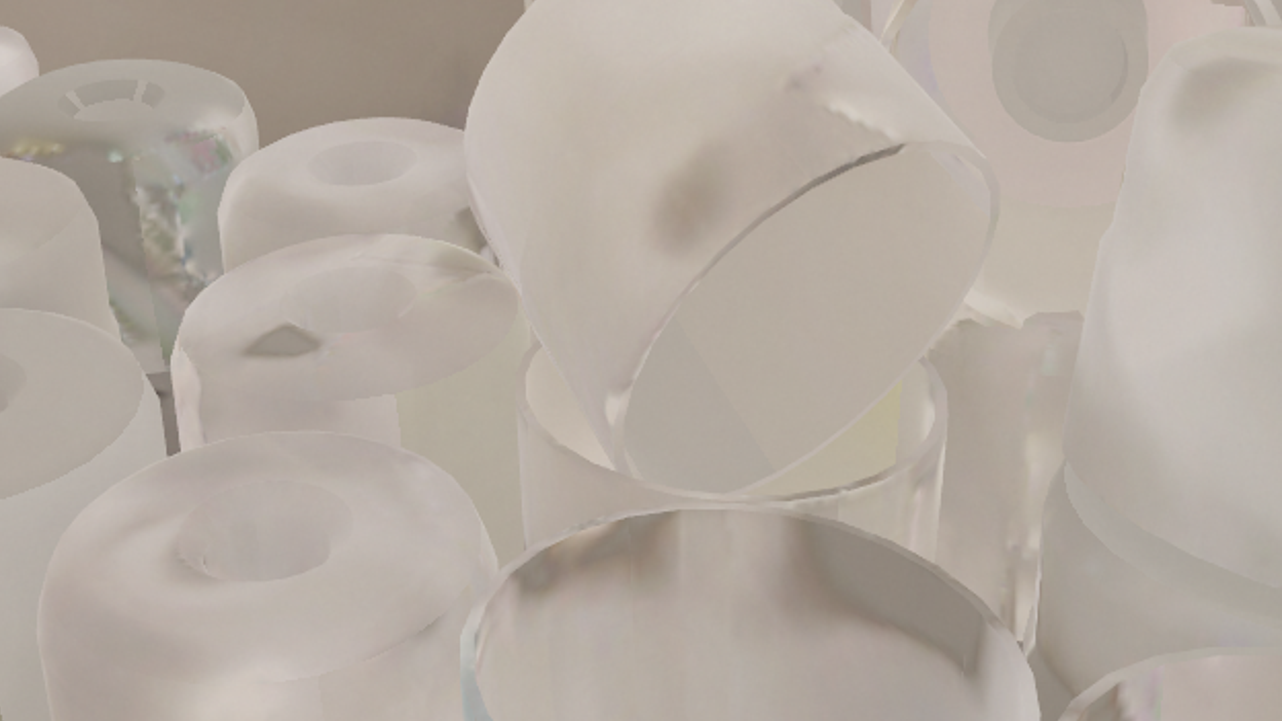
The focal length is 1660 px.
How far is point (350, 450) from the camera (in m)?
0.221
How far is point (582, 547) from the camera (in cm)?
20.2
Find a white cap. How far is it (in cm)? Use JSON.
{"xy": [623, 146], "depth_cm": 20.7}
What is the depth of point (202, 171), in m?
0.331
